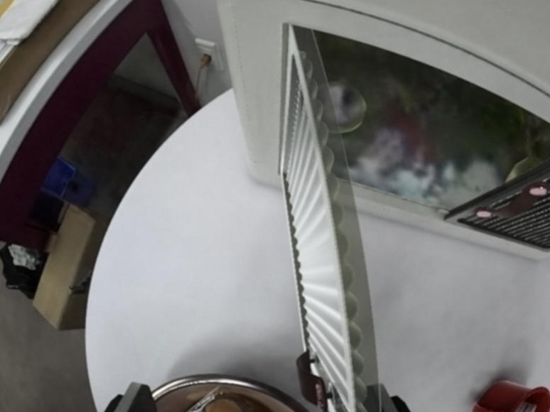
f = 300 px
To line up with the point at (x=111, y=247), the gripper must shift left.
Getting the TCP in line with the point at (x=501, y=378) takes 13 inches right and 8 inches down.
The approach depth from the fingertips to the point at (x=501, y=378) is about 6 inches.
The approach depth from the fingertips to the point at (x=111, y=247) is about 9 inches.
